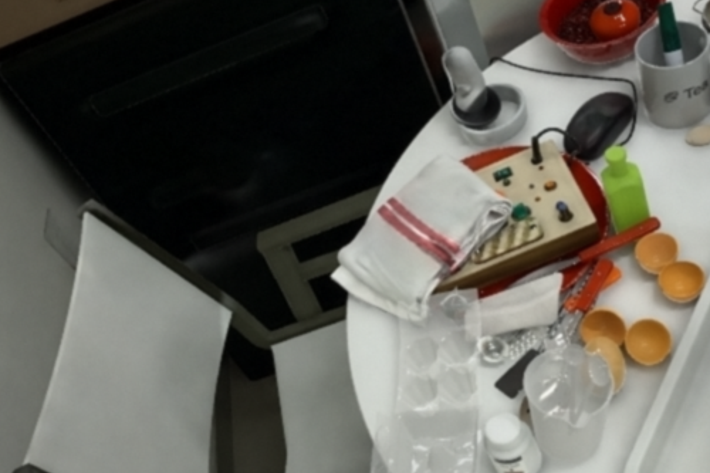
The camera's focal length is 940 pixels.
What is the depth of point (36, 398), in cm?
133.4
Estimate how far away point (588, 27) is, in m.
1.245
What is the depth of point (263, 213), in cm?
168.2
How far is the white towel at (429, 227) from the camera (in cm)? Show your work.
True size ≈ 20.1 cm
Edge pixels: (360, 300), (478, 177)
Apparent size = √((478 − 360)² + (300 − 177)²) = 170 px
Distance = focal length × true size ÷ apparent size = 940 × 20.1 ÷ 170 = 111.1 cm
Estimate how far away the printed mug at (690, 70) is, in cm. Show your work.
True size ≈ 11.8 cm
Edge pixels: (682, 21), (700, 122)
Apparent size = √((700 − 682)² + (122 − 21)²) = 103 px
Distance = focal length × true size ÷ apparent size = 940 × 11.8 ÷ 103 = 107.7 cm
